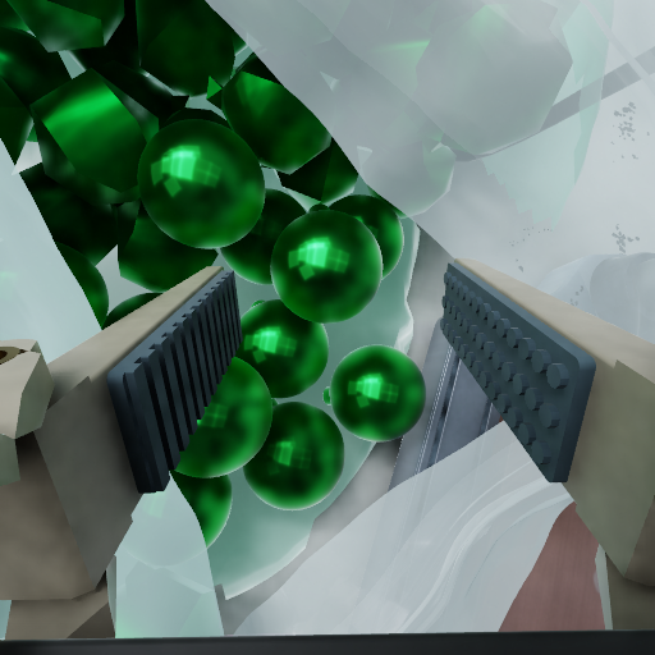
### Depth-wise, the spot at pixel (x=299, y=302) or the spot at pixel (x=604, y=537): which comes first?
The spot at pixel (x=604, y=537).

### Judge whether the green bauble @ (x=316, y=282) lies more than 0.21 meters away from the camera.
No.

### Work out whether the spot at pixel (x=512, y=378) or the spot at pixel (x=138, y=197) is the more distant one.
The spot at pixel (x=138, y=197).

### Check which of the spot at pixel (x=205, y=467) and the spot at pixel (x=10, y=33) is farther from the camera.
The spot at pixel (x=10, y=33).

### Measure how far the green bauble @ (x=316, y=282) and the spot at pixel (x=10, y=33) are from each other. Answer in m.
Approx. 0.135 meters.

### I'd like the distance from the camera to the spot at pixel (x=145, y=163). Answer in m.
Approx. 0.107 meters.

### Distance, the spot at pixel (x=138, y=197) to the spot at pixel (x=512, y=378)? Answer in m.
Approx. 0.132 meters.

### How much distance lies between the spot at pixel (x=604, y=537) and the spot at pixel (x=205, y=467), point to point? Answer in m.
Approx. 0.092 meters.

